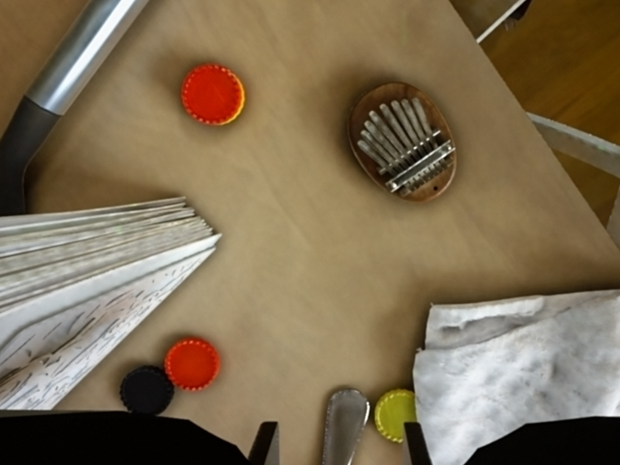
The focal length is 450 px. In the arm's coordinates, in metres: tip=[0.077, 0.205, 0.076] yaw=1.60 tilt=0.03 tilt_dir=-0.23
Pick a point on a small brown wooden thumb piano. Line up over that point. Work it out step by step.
Small brown wooden thumb piano: pixel (395, 114)
Where the gripper would land: (347, 346)
Error right in the image ≈ 0.027 m
Error up in the image ≈ 0.138 m
Image right, in the arm's axes = (cos(yaw), sin(yaw)) = (cos(1.60), sin(1.60)) = (-0.029, 1.000)
Image up, in the arm's axes = (-sin(yaw), cos(yaw)) = (-1.000, -0.029)
Move = error right × image right + error up × image up = 0.027 × (-0.029, 1.000) + 0.138 × (-1.000, -0.029) = (-0.139, 0.023) m
Target = tip + move = (0.077, 0.205) + (-0.139, 0.023) = (-0.062, 0.228) m
Distance to move = √((-0.139)² + 0.023²) = 0.141 m
Lined up to begin with (within 0.02 m)? 0.141 ≥ 0.02, so no
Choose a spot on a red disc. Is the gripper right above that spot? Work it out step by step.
Red disc: pixel (201, 364)
Where the gripper would land: (347, 346)
Error right in the image ≈ -0.088 m
Error up in the image ≈ -0.009 m
Image right, in the arm's axes = (cos(yaw), sin(yaw)) = (cos(1.60), sin(1.60)) = (-0.029, 1.000)
Image up, in the arm's axes = (-sin(yaw), cos(yaw)) = (-1.000, -0.029)
Move = error right × image right + error up × image up = -0.088 × (-0.029, 1.000) + (-0.009) × (-1.000, -0.029) = (0.012, -0.088) m
Target = tip + move = (0.077, 0.205) + (0.012, -0.088) = (0.089, 0.117) m
Distance to move = √(0.012² + (-0.088)²) = 0.089 m
Lined up (within 0.02 m)? 0.089 ≥ 0.02, so no
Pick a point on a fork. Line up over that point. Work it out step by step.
Fork: pixel (344, 409)
Where the gripper would land: (347, 346)
Error right in the image ≈ -0.002 m
Error up in the image ≈ -0.038 m
Image right, in the arm's axes = (cos(yaw), sin(yaw)) = (cos(1.60), sin(1.60)) = (-0.029, 1.000)
Image up, in the arm's axes = (-sin(yaw), cos(yaw)) = (-1.000, -0.029)
Move = error right × image right + error up × image up = -0.002 × (-0.029, 1.000) + (-0.038) × (-1.000, -0.029) = (0.038, -0.001) m
Target = tip + move = (0.077, 0.205) + (0.038, -0.001) = (0.115, 0.204) m
Distance to move = √(0.038² + (-0.001)²) = 0.038 m
Lined up to begin with (within 0.02 m)? 0.038 ≥ 0.02, so no
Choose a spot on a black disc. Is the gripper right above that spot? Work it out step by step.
Black disc: pixel (156, 392)
Where the gripper would land: (347, 346)
Error right in the image ≈ -0.117 m
Error up in the image ≈ -0.028 m
Image right, in the arm's axes = (cos(yaw), sin(yaw)) = (cos(1.60), sin(1.60)) = (-0.029, 1.000)
Image up, in the arm's axes = (-sin(yaw), cos(yaw)) = (-1.000, -0.029)
Move = error right × image right + error up × image up = -0.117 × (-0.029, 1.000) + (-0.028) × (-1.000, -0.029) = (0.031, -0.116) m
Target = tip + move = (0.077, 0.205) + (0.031, -0.116) = (0.108, 0.089) m
Distance to move = √(0.031² + (-0.116)²) = 0.120 m
Lined up (within 0.02 m)? 0.120 ≥ 0.02, so no
